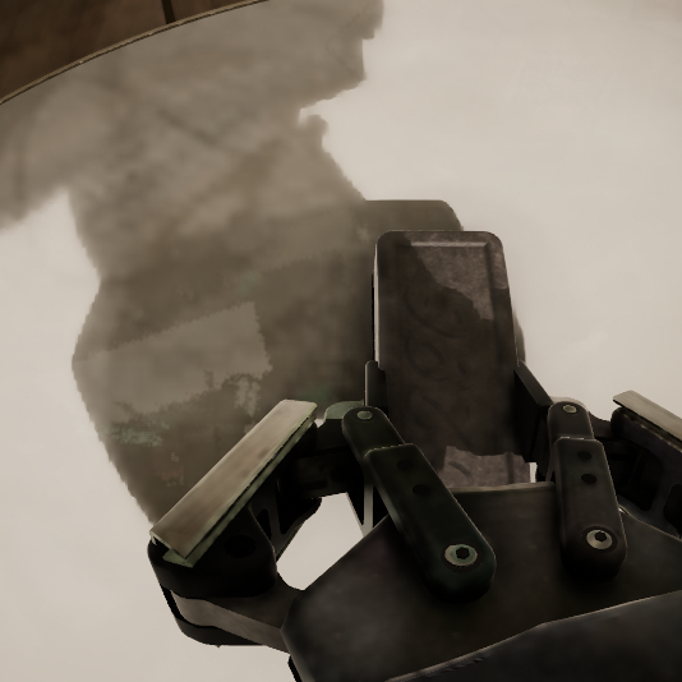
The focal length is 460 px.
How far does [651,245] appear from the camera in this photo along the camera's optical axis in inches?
7.96

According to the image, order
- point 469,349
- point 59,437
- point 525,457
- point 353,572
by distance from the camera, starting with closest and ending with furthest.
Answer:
1. point 353,572
2. point 525,457
3. point 469,349
4. point 59,437

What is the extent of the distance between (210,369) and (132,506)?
0.07 metres

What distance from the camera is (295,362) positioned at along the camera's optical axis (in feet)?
0.62

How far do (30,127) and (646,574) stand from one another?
402 mm

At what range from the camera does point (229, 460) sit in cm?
9.7

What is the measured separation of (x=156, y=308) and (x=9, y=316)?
9.2 centimetres

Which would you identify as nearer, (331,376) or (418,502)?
(418,502)

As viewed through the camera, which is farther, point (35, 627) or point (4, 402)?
point (4, 402)

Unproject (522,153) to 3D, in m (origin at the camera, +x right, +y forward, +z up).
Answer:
(0.101, 0.228, 0.103)

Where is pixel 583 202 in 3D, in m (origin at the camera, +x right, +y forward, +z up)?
(0.128, 0.214, 0.072)

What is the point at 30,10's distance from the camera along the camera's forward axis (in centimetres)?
36.8

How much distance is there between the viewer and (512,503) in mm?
89

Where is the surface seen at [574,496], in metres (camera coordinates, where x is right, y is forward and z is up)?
(0.045, 0.079, -0.031)

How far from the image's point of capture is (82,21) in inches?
13.01

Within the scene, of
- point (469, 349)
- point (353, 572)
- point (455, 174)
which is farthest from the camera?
point (455, 174)

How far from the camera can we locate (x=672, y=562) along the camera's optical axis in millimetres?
65

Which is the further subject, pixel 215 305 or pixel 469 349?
pixel 215 305

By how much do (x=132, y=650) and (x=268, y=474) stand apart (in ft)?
0.41

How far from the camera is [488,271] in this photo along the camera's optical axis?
168 mm

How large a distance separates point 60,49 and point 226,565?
1.484 feet

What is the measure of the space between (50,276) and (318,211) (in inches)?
5.78

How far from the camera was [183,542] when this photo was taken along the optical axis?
0.240 feet
